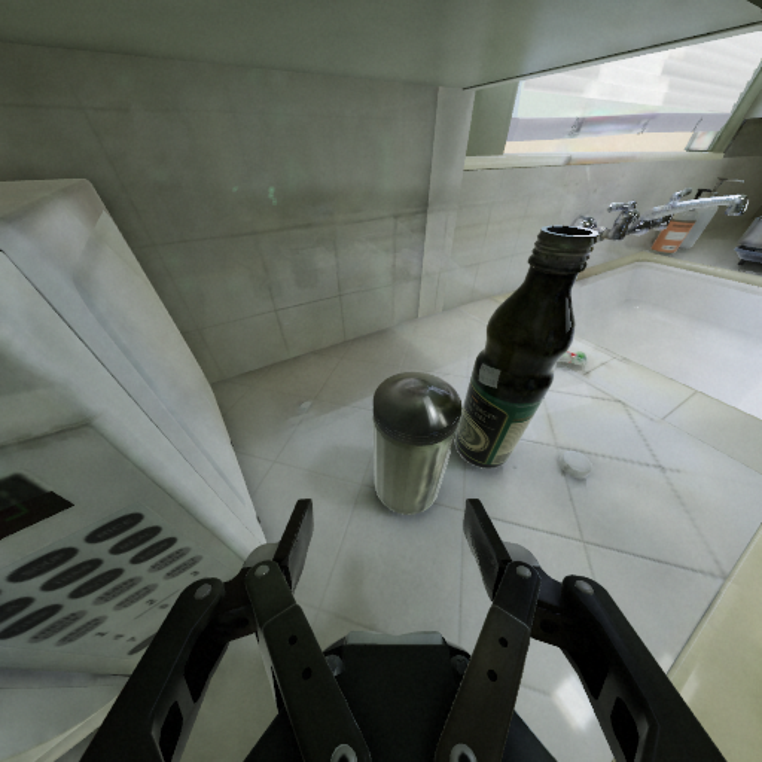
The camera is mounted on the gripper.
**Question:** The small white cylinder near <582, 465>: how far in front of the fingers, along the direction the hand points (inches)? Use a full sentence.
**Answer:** The forward distance from the fingertips along the approach axis to the small white cylinder near <582, 465> is 5in.

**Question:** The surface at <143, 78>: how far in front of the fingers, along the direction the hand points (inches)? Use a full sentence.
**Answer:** The forward distance from the fingertips along the approach axis to the surface at <143, 78> is 7in.

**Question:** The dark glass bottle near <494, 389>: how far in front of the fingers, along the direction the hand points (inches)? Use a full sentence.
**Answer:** The forward distance from the fingertips along the approach axis to the dark glass bottle near <494, 389> is 3in.

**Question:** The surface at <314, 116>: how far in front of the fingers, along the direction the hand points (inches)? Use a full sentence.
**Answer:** The forward distance from the fingertips along the approach axis to the surface at <314, 116> is 10in.

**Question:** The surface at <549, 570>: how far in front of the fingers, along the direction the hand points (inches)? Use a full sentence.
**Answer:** The forward distance from the fingertips along the approach axis to the surface at <549, 570> is 2in.

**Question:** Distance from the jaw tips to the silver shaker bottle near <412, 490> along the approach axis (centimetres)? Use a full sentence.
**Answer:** Along the tool axis, the silver shaker bottle near <412, 490> sits beyond the tool tip by 6cm.

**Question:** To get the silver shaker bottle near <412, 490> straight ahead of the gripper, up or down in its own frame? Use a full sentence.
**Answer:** To aim directly at the silver shaker bottle near <412, 490>, the end effector must shift, in its own frame, down.

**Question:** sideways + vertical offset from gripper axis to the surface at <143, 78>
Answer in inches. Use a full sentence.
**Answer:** Aligning the claw with the surface at <143, 78> in the gripper frame takes 9in to the left and 12in up.

